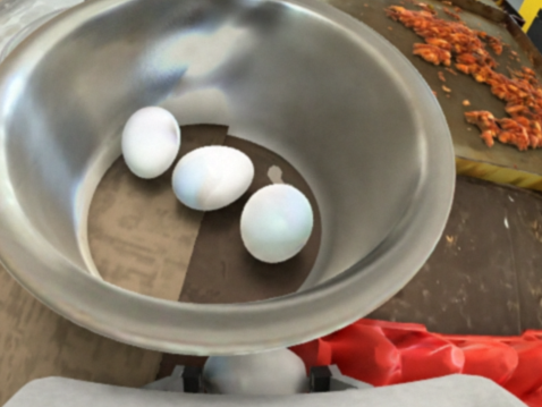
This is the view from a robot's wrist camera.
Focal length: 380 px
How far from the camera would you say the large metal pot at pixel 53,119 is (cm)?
Around 20.1 centimeters.
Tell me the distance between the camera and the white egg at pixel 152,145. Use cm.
Depth: 25.1 centimeters.
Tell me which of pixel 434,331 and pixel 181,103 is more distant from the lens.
My answer is pixel 181,103.
